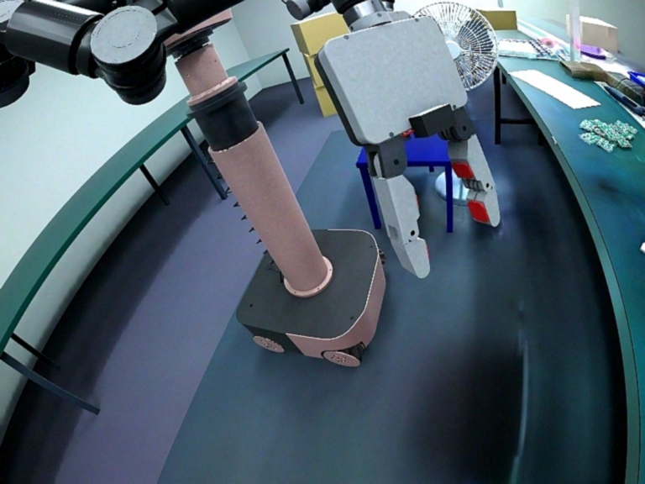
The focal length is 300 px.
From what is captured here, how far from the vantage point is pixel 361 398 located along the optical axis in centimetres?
97.8

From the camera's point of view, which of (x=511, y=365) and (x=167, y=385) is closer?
(x=511, y=365)

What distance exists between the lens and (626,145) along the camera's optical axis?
437 mm

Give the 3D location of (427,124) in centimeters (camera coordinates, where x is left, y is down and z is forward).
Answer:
(-9.9, -11.0, 25.6)

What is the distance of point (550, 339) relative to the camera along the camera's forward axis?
86.3 centimetres

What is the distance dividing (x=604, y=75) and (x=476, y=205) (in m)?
1.117

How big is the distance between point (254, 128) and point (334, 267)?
604mm

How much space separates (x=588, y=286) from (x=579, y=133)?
774mm

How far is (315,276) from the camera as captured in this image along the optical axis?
1.025m

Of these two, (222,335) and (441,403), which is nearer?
(441,403)

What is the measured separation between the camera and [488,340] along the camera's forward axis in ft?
3.164

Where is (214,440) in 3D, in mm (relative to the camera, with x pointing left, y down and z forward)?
(442, 813, 986)

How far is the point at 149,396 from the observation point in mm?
1210

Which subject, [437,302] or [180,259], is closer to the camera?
[437,302]

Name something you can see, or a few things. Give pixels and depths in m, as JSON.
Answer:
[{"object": "white card sheet", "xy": [532, 76], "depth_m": 0.808}, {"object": "pedestal fan", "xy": [459, 41], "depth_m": 0.897}]

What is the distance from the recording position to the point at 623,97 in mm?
537

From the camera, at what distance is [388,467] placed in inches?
30.45

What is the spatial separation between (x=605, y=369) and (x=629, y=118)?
0.867m
